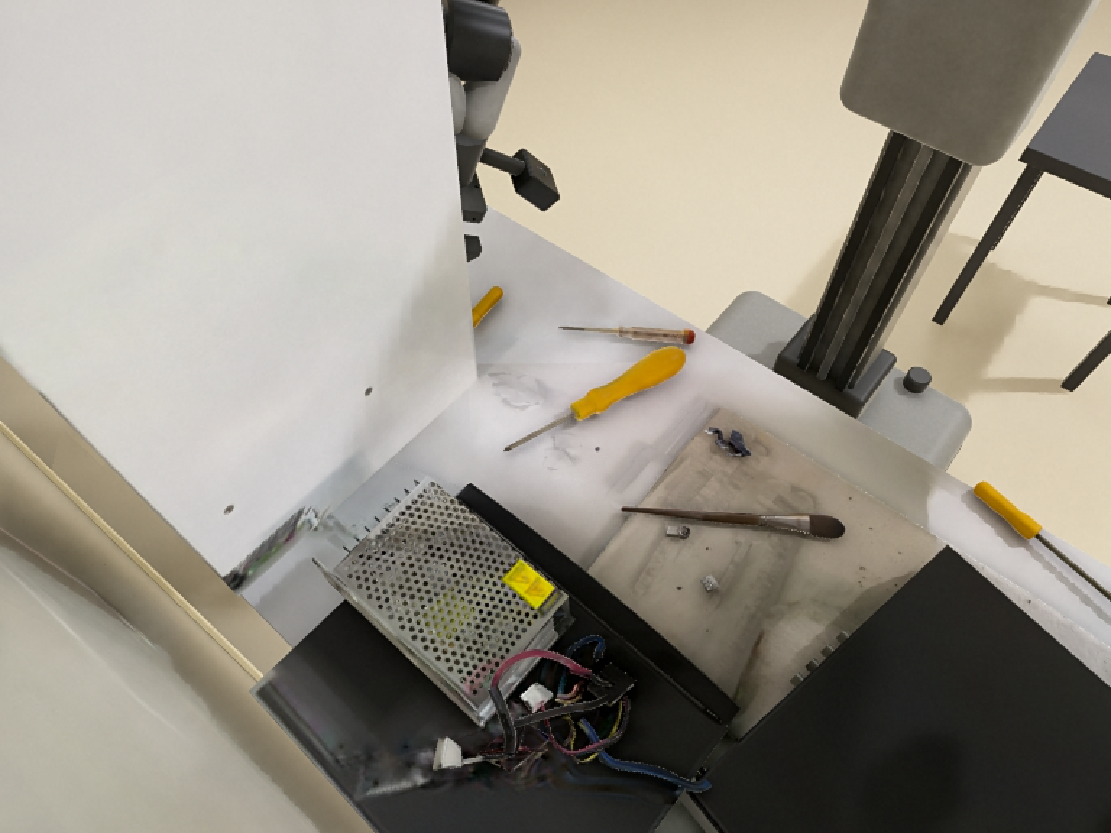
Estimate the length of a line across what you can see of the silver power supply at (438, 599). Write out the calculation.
Real size ≈ 9.8 cm
Edge pixels: (395, 646), (499, 536)
Size in pixels = √((499 - 395)² + (646 - 536)²) = 151 px
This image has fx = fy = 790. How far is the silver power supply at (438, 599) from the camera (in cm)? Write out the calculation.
Depth = focal length · real size / size in pixels = 790 · 9.8 / 151 = 51.3 cm
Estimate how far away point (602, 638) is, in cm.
53.9
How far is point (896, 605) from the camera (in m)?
0.547
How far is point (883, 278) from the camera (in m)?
1.065
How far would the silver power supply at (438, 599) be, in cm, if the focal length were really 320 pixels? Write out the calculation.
Depth = focal length · real size / size in pixels = 320 · 9.8 / 151 = 20.8 cm
